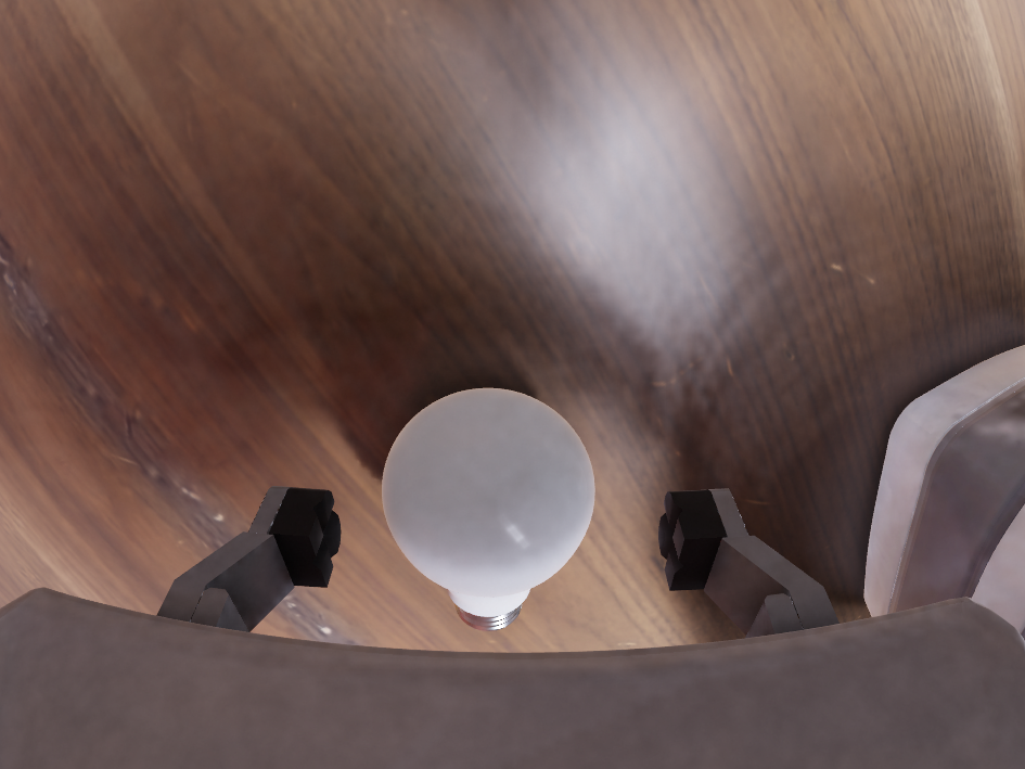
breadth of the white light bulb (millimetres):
55
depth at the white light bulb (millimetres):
131
